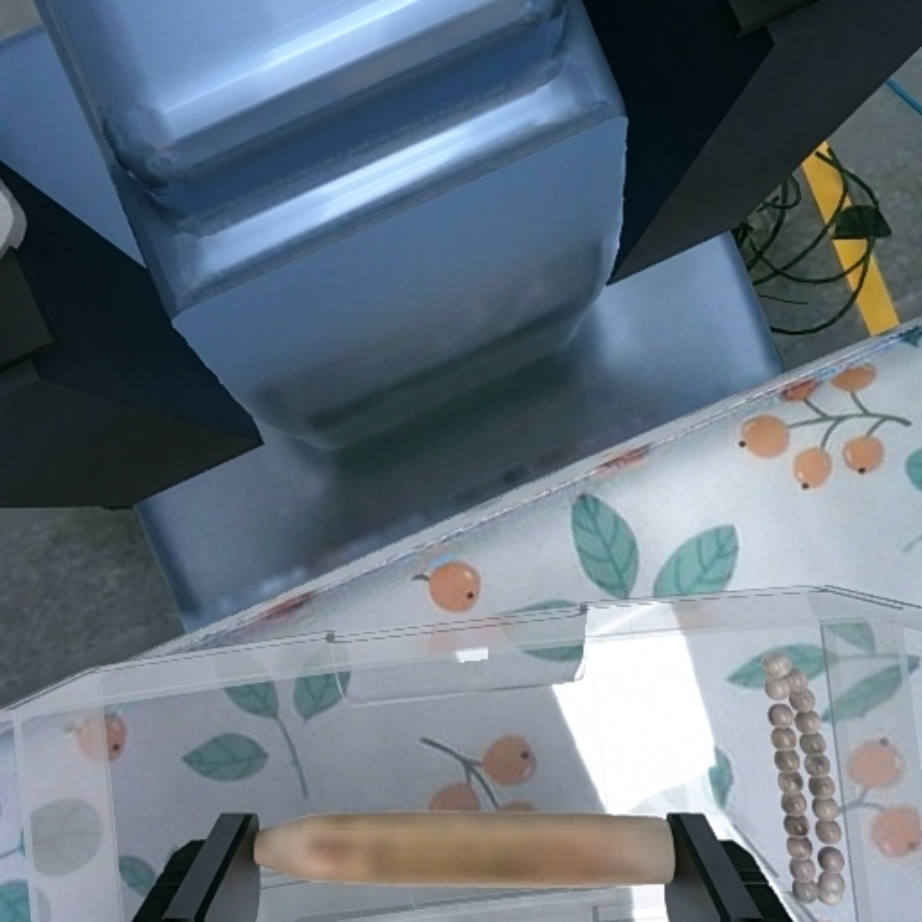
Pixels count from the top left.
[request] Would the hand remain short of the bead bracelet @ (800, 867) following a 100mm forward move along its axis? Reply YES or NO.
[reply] NO
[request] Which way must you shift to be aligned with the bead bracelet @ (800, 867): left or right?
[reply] right
